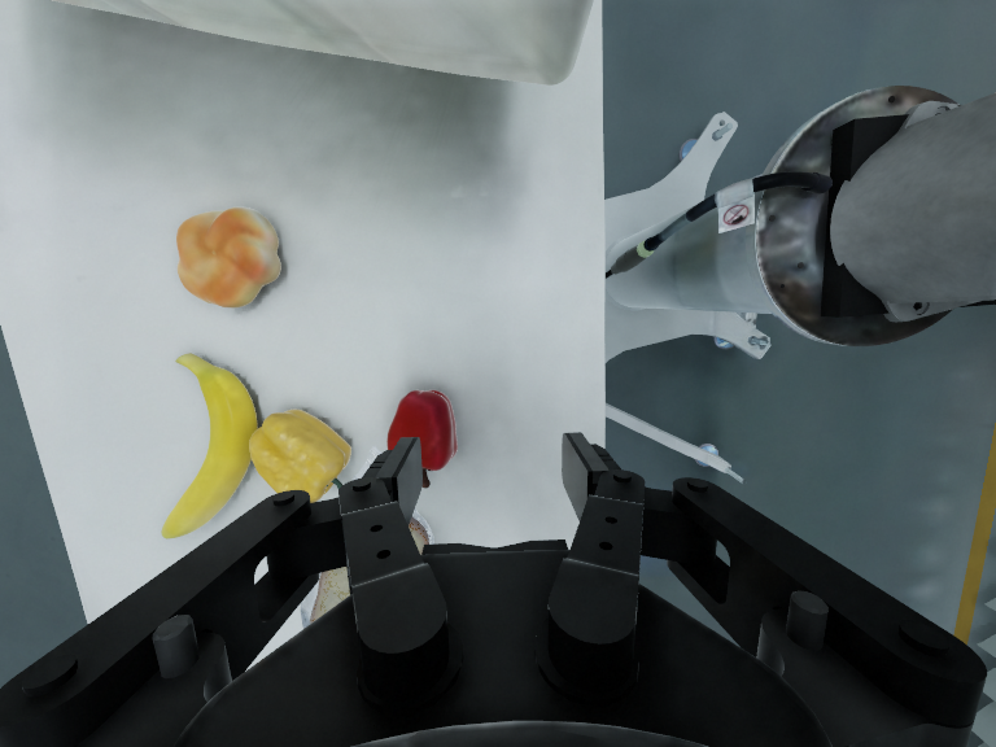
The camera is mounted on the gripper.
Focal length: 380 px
Operator: Checking: how far is the orange bread roll seen at (218, 252) from the yellow banana seen at (225, 477), in inches?
Robot: Around 8 in.
Operator: Planning a pinch grasp: is the orange bread roll seen at (218, 252) narrower than the 5.1 in finger gap? True or false?
Robot: True.
